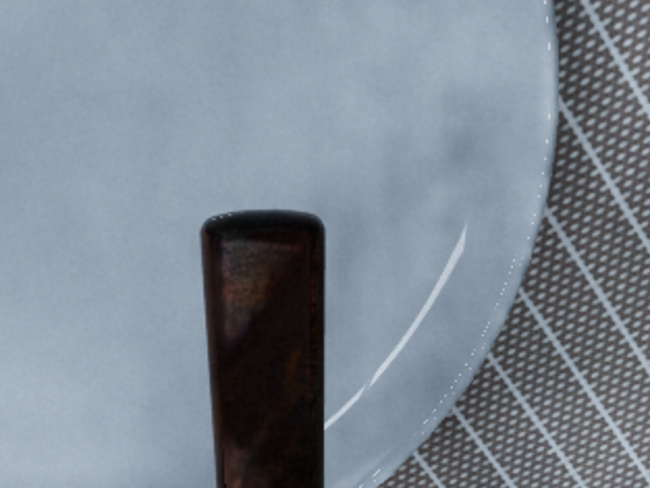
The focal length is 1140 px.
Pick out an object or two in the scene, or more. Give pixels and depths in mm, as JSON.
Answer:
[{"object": "dark brown handled fork", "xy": [271, 405], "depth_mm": 168}]

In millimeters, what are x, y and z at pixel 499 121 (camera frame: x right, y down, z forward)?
(31, -21, 207)

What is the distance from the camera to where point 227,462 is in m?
0.171

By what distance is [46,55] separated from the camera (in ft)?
0.681

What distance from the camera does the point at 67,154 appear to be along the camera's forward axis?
0.214 meters

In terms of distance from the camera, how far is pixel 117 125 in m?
0.213

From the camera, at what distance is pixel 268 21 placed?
208mm

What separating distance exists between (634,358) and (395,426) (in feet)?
0.176

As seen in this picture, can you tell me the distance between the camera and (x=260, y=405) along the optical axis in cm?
16.8

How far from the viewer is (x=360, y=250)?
22.2 centimetres

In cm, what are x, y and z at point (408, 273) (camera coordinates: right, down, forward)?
(1.6, 0.6, 22.1)

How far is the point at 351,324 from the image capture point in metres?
0.226
